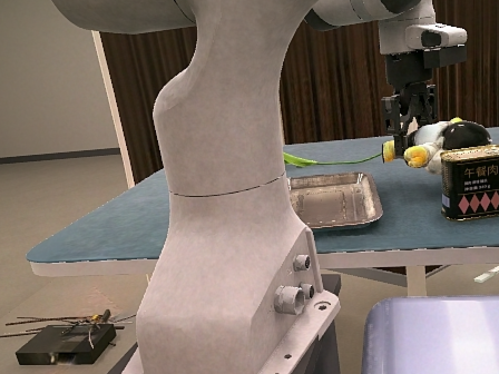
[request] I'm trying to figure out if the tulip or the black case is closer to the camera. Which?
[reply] tulip
